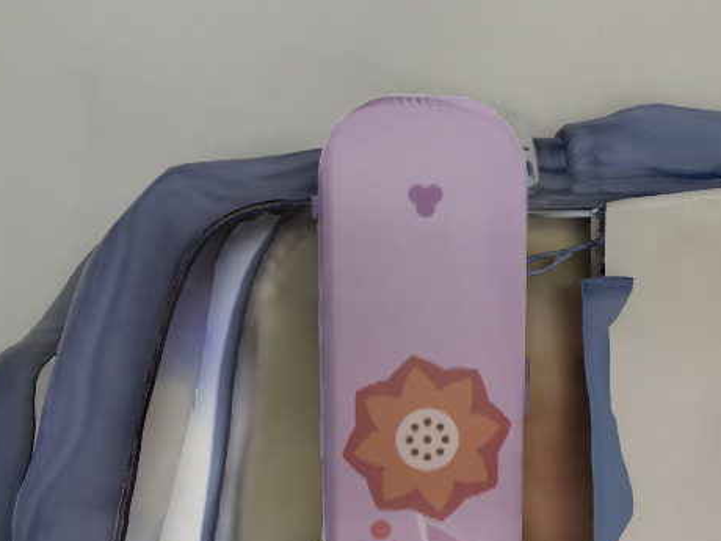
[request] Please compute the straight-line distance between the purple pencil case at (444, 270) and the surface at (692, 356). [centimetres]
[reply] 9.6 cm.
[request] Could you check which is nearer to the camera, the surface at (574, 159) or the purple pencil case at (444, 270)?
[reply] The purple pencil case at (444, 270).
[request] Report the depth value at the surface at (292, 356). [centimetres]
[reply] 27.0 cm.
